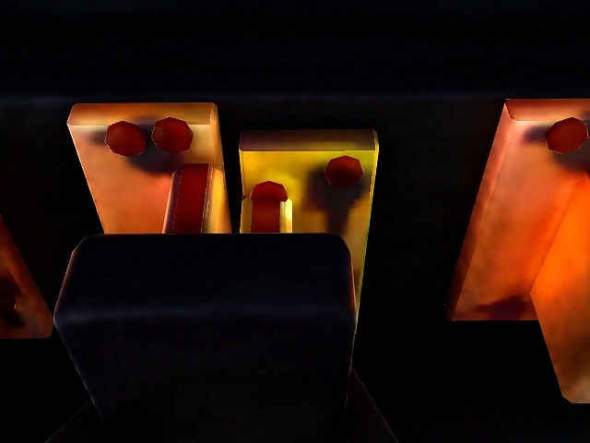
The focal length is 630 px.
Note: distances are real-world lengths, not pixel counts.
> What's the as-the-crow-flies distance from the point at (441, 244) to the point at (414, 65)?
Somewhere around 38 mm.
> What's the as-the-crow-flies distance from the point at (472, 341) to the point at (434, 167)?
Somewhere around 91 mm.
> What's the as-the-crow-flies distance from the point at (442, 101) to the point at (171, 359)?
Somewhere around 58 mm.
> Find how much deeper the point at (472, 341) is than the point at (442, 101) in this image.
Just about 85 mm.
